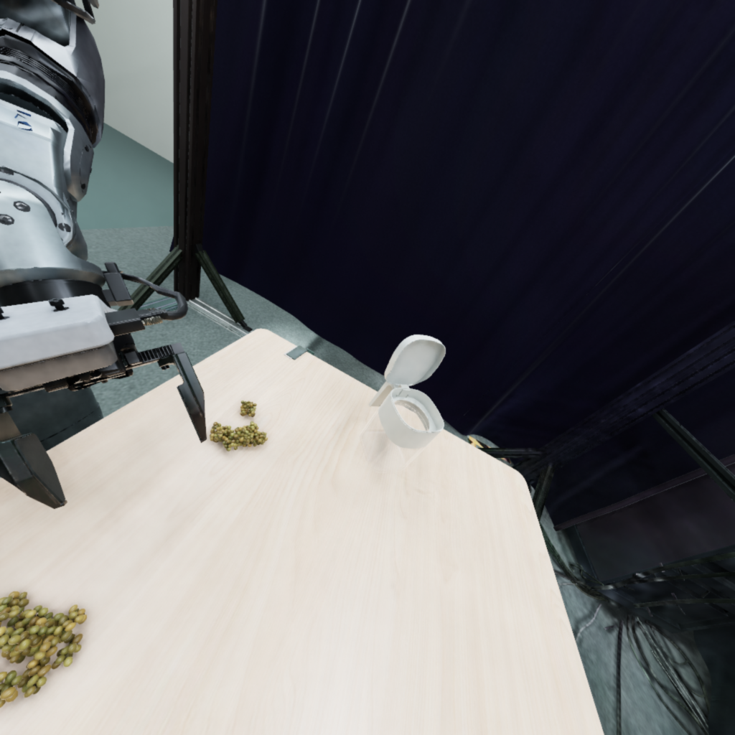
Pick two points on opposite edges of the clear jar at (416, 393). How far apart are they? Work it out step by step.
Actual size ≈ 20.0 cm
Edge pixels: (378, 472), (441, 342)
Apparent size = √((441 - 378)² + (472 - 342)²) = 144 px
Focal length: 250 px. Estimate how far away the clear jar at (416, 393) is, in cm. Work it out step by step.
Depth = focal length × actual size / apparent size = 250 × 20.0 / 144 = 34.7 cm
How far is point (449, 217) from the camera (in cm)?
124.3
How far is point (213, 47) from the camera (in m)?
0.854
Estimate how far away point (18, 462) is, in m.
0.154
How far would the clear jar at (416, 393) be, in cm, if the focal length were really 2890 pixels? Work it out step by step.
Depth = focal length × actual size / apparent size = 2890 × 20.0 / 144 = 401.4 cm
